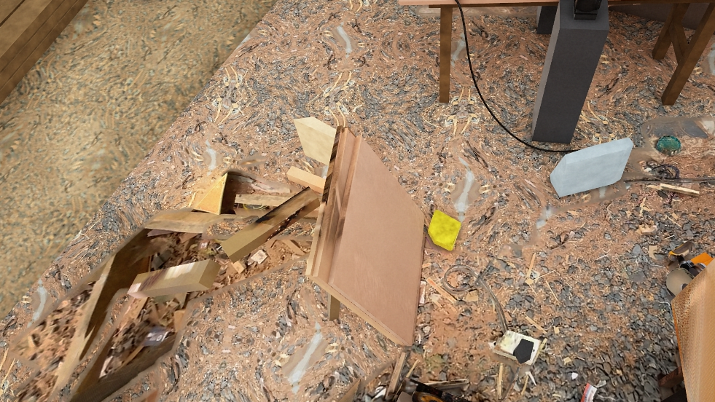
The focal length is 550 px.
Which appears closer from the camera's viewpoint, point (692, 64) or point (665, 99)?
point (692, 64)

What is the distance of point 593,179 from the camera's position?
75.41 inches

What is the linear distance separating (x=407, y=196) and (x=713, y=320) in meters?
0.966

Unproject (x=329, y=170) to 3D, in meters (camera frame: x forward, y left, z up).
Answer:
(1.533, 0.078, 0.085)

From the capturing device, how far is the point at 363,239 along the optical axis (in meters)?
1.559

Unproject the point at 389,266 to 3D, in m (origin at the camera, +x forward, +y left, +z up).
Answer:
(1.676, -0.099, -0.201)

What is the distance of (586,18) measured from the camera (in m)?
1.636

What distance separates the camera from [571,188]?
75.95 inches

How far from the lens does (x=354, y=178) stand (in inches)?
61.61

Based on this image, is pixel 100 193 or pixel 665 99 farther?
pixel 100 193

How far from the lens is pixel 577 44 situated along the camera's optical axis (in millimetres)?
1674

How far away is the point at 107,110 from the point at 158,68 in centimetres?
30.9

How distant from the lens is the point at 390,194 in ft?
5.745

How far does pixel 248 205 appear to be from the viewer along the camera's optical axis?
1953 mm

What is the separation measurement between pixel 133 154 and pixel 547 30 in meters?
1.854

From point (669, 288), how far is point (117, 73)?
2471 mm

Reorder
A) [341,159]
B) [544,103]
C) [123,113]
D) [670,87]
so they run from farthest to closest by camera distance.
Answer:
[123,113]
[670,87]
[544,103]
[341,159]
